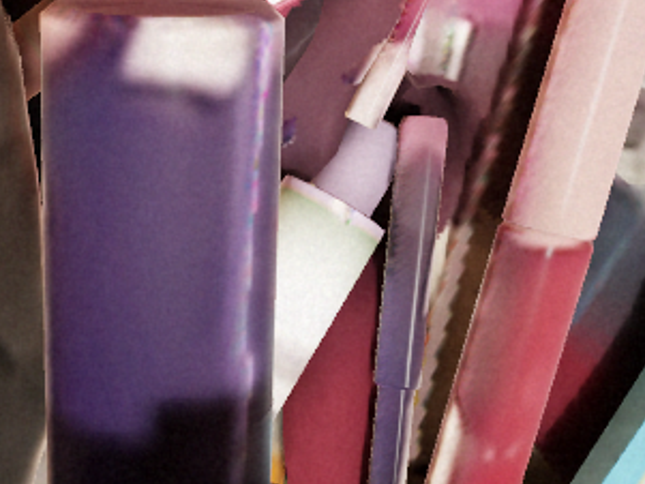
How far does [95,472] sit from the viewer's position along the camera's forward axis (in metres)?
0.094

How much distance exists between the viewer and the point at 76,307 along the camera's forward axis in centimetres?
8.9

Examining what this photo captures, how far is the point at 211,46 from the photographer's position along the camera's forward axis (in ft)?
0.267

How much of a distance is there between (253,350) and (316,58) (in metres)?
0.120

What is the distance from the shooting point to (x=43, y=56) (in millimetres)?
84

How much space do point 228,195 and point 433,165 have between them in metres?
0.123

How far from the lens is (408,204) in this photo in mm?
207

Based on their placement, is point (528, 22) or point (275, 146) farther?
point (528, 22)

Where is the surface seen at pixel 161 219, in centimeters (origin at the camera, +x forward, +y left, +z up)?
(8.5, 1.3, 0.2)

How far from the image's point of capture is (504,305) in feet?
0.633

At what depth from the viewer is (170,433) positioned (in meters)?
0.093

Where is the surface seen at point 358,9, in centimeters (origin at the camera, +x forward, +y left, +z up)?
(20.2, -0.7, 4.3)

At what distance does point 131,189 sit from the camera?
0.084 metres

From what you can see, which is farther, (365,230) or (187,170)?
(365,230)
